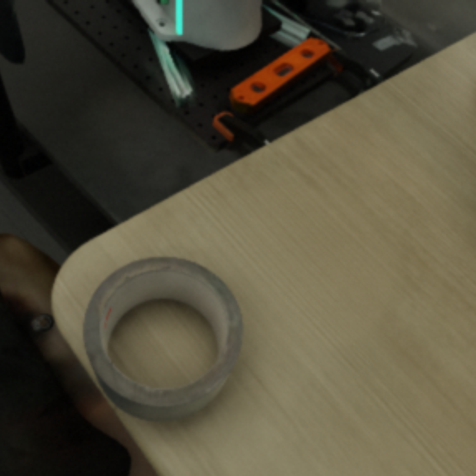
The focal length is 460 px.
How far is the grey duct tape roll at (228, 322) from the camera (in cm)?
28.2
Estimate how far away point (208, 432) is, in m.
0.296
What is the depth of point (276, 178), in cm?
41.5
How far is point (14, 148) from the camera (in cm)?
53.0
